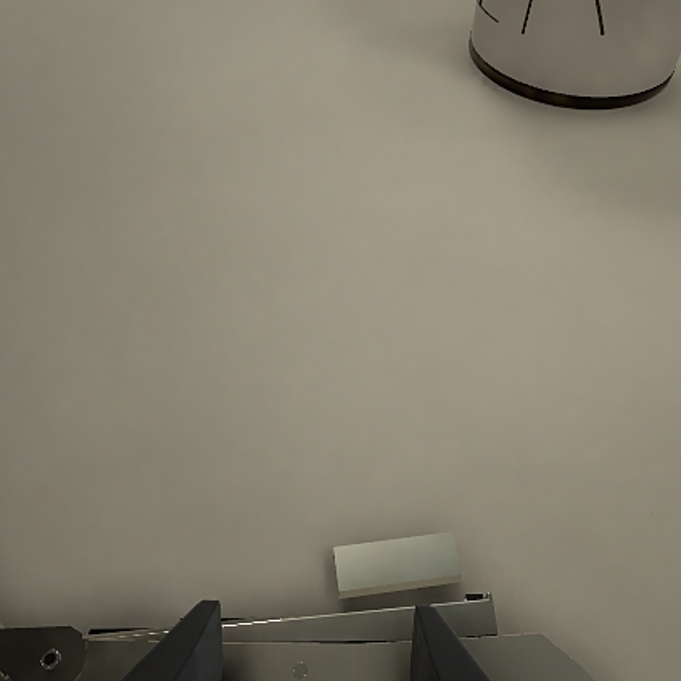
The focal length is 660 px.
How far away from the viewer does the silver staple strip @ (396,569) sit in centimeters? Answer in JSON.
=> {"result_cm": 13.2}
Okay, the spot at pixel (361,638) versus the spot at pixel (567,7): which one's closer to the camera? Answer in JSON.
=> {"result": "spot at pixel (361,638)"}
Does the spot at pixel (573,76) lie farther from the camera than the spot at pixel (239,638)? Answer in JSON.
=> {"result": true}
